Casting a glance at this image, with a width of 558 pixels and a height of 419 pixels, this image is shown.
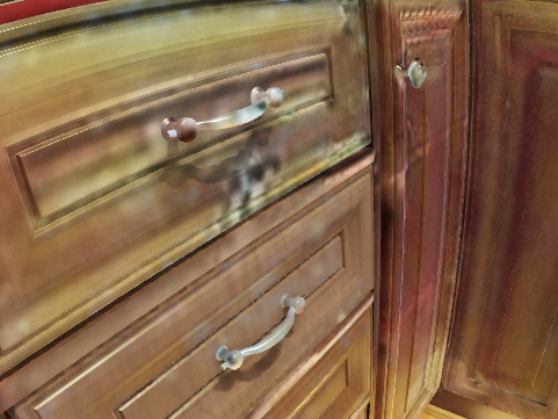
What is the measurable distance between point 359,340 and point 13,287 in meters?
0.400

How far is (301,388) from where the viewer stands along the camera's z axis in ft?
1.373

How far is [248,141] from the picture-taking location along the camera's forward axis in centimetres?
30.8

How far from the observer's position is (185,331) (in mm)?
282

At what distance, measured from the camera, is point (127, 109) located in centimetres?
23.4

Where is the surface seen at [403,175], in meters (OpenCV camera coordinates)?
(0.132, -0.037, 0.484)

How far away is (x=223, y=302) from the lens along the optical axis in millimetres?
306

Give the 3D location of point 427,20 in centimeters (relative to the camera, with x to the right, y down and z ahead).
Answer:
(16.5, -21.5, 47.6)

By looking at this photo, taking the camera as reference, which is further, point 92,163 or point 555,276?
point 555,276

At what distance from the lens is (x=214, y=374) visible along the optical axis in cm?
32.4

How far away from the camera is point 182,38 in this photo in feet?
0.786

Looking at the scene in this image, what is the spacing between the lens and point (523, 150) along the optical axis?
0.608m

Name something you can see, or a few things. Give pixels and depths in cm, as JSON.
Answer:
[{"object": "cabinet door", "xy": [549, 130], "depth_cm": 56.7}, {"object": "narrow drawer", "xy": [312, 401], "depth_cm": 45.9}]

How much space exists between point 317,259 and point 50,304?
0.249 metres

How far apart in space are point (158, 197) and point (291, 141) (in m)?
0.121

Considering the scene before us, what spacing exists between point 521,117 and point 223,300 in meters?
0.516

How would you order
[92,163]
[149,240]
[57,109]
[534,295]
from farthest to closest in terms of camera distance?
[534,295] > [149,240] > [92,163] > [57,109]

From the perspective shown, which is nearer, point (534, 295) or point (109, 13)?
point (109, 13)
